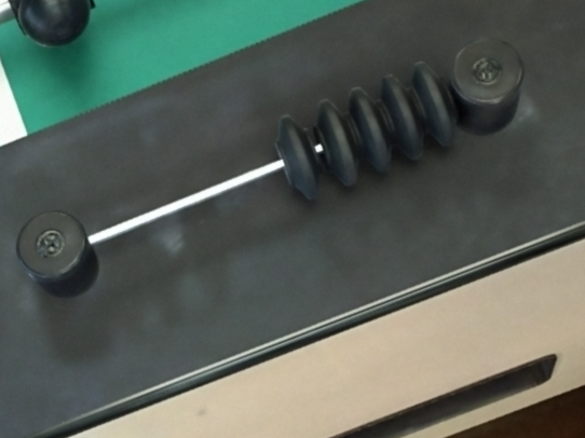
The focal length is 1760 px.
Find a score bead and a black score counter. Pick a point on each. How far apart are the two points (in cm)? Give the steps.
Score bead: pixel (307, 163), depth: about 62.5 cm
Black score counter: pixel (59, 257), depth: about 63.4 cm
Gap in the image plane: about 9.4 cm
Depth gap = 63.4 - 62.5 = 0.9 cm
Distance = sqrt(gap in the image plane^2 + depth gap^2) = sqrt(9.4^2 + 0.9^2) = 9.4 cm
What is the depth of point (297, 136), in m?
0.625
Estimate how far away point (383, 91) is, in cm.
63.2
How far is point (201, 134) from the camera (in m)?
0.670
